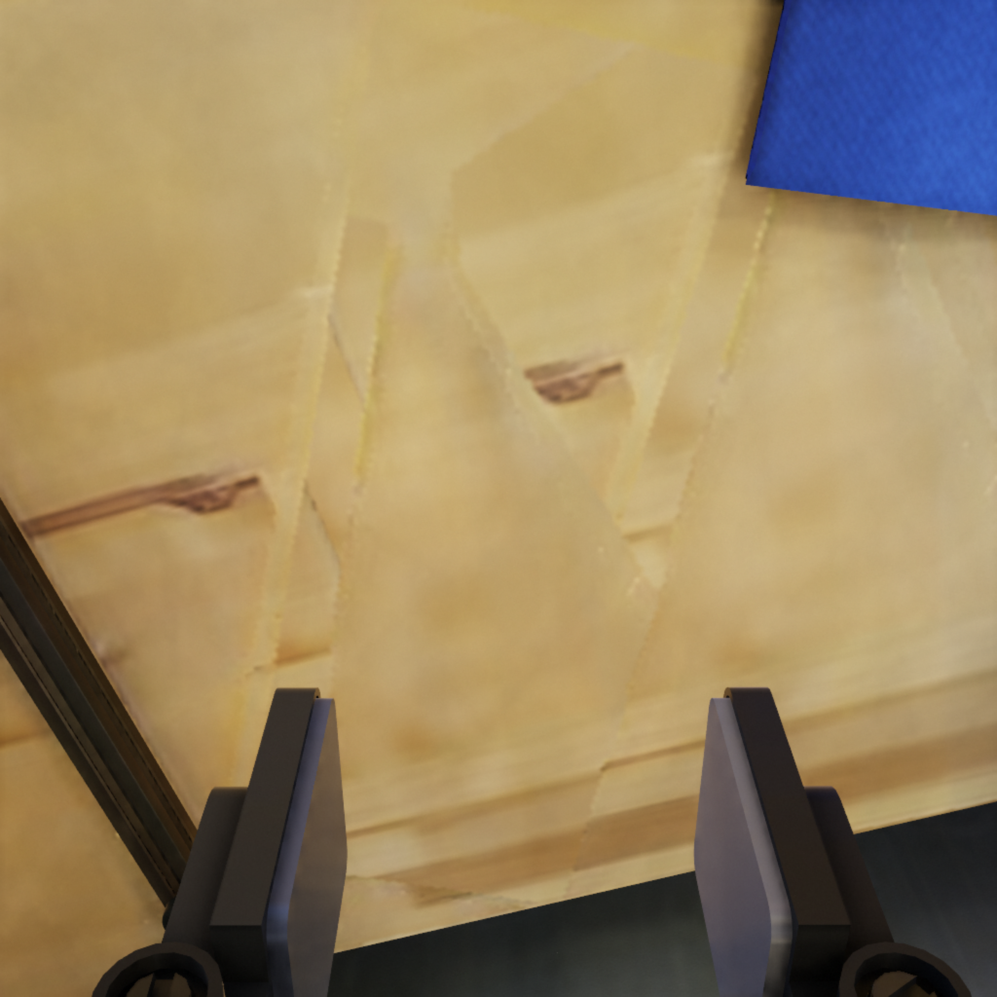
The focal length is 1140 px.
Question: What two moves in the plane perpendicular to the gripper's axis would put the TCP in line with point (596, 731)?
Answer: Right: 0.037 m and down: 0.199 m.

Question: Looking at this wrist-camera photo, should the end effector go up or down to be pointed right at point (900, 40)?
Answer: Up.

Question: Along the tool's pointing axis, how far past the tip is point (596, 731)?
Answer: 0.249 m.

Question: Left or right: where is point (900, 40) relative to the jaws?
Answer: Right.

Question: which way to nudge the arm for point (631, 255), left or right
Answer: Right.

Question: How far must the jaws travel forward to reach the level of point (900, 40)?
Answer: 0.233 m.

